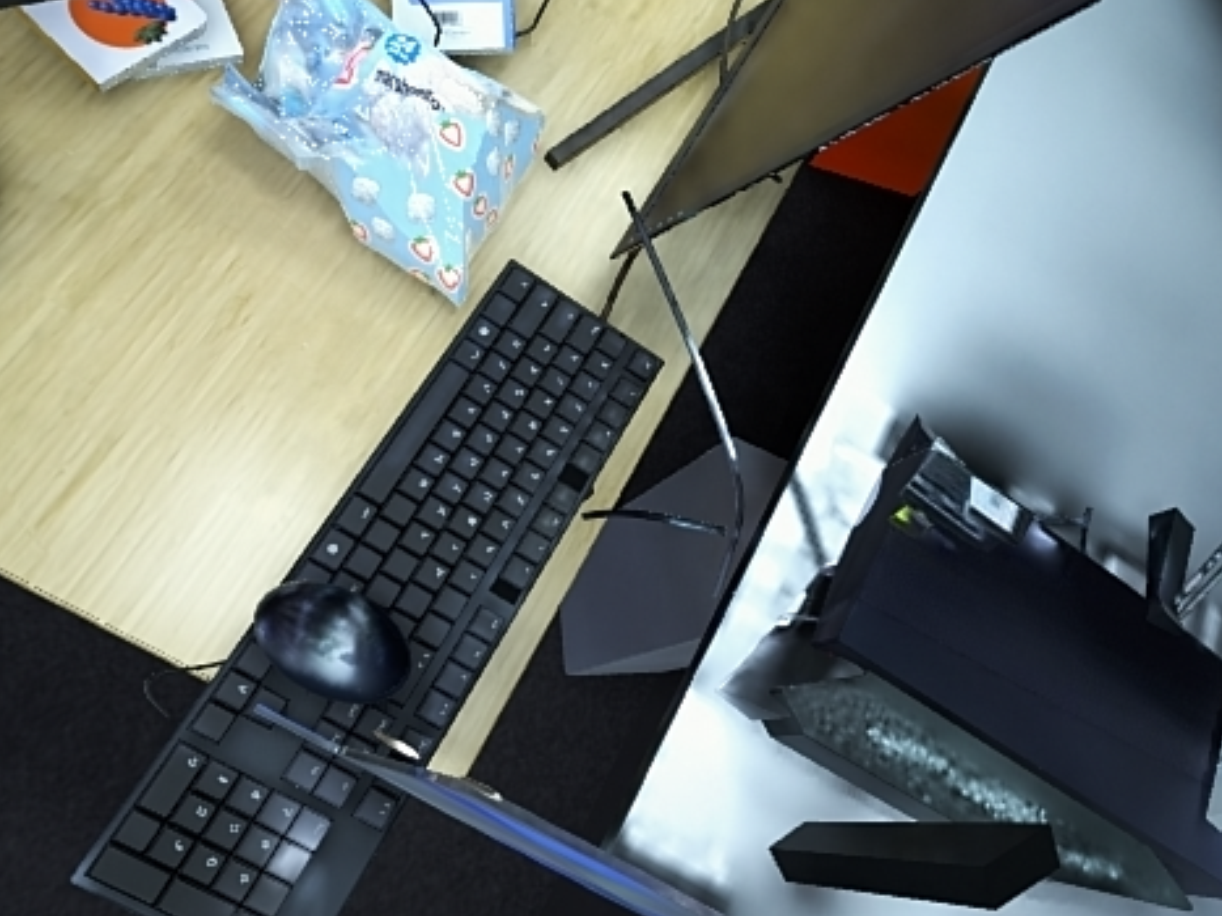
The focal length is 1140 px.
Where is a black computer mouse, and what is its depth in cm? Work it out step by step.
Pixel: (299, 629)
Opposite edges: (256, 604), (407, 680)
Size in the image = √((407 − 256)² + (680 − 604)²) = 169 px
True size ≈ 9.4 cm
Distance = focal length × true size ÷ size in the image = 1140 × 9.4 ÷ 169 = 63.4 cm
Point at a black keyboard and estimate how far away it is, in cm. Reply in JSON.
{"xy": [495, 456], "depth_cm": 74.2}
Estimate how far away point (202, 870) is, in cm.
60.5
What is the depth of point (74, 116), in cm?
75.5
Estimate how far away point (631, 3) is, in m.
0.97
